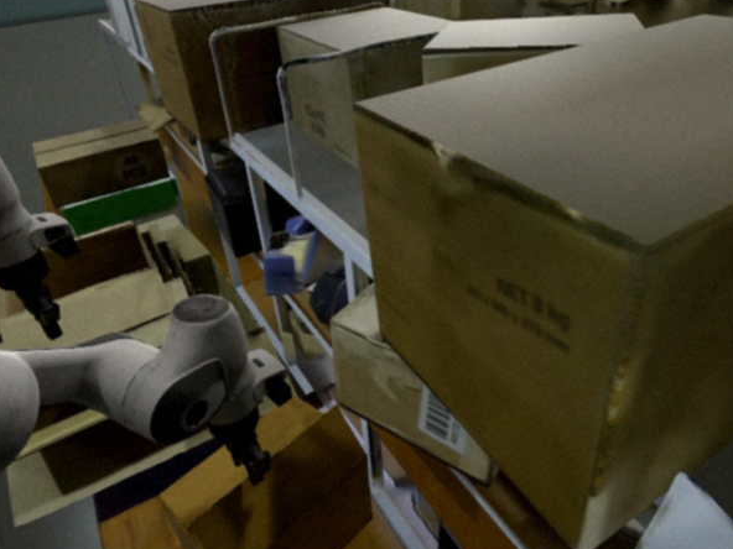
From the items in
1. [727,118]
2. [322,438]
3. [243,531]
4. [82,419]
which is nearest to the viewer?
[727,118]

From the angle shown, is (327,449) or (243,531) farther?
(327,449)

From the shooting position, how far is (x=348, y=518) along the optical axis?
1036 millimetres

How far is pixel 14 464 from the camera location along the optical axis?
110.2 centimetres

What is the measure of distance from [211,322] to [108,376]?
0.435 ft

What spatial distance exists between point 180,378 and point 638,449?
0.460m

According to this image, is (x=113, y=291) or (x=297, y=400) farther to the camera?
(x=113, y=291)

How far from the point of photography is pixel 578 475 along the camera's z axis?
14.38 inches

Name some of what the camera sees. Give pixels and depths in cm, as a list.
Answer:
- brown cardboard box (658, 315): 28.3 cm
- white carton (119, 10): 203.3 cm

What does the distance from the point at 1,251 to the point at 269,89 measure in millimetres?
650

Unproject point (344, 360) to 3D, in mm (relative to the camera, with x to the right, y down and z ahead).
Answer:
(-30, 118, 728)

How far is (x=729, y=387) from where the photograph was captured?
404 millimetres

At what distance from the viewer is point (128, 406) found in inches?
23.43

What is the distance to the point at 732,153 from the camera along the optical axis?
12.68 inches

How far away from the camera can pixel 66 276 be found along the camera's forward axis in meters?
1.388

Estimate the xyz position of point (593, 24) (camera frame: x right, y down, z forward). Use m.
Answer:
(0.346, -0.382, 0.794)

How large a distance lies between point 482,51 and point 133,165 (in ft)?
4.665

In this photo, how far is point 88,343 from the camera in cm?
63.8
